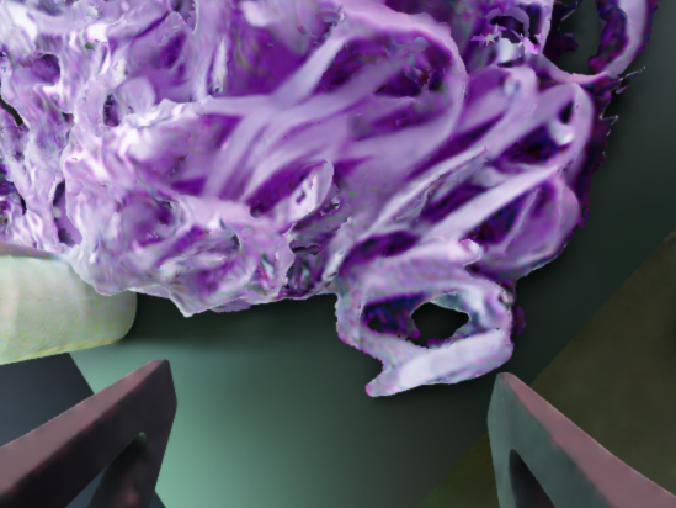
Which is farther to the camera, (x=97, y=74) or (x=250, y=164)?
(x=97, y=74)

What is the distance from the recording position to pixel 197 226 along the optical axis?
0.648 ft

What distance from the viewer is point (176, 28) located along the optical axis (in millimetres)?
216

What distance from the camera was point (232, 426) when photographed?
0.249 m

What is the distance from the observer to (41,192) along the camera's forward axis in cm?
28.5

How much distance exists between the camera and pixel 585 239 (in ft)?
0.596

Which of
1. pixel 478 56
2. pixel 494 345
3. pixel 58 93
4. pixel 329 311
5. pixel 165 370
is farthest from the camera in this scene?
pixel 58 93

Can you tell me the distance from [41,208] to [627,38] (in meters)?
0.310

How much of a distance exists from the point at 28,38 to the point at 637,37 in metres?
0.301

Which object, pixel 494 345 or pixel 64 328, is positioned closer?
pixel 494 345

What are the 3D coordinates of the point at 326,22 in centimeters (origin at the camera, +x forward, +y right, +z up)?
(18.3, -0.4, 8.8)

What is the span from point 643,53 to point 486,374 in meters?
0.136

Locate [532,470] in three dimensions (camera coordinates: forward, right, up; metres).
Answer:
(0.080, 0.032, -0.036)

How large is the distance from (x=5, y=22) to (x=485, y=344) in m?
0.306

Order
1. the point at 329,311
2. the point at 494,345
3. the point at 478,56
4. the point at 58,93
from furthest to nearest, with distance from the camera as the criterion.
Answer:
1. the point at 58,93
2. the point at 329,311
3. the point at 478,56
4. the point at 494,345

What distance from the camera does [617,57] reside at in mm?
176

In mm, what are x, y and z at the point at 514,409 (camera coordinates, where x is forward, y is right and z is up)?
(89, 33, -29)

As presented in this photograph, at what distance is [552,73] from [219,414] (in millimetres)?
222

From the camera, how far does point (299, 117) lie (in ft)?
0.625

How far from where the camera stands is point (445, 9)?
0.200 metres

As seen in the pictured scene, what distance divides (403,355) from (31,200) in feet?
0.790

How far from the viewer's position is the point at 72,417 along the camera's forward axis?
0.075 meters

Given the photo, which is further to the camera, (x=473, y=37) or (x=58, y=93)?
(x=58, y=93)
